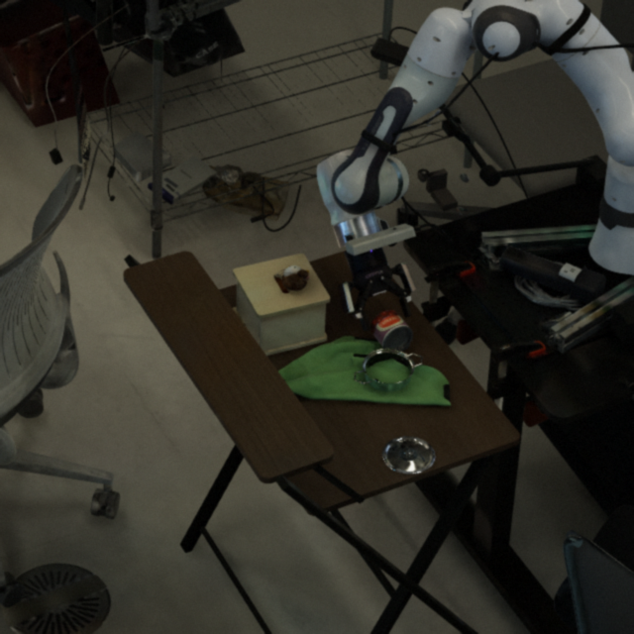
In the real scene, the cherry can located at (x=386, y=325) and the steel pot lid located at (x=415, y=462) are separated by 1 foot, point to point.
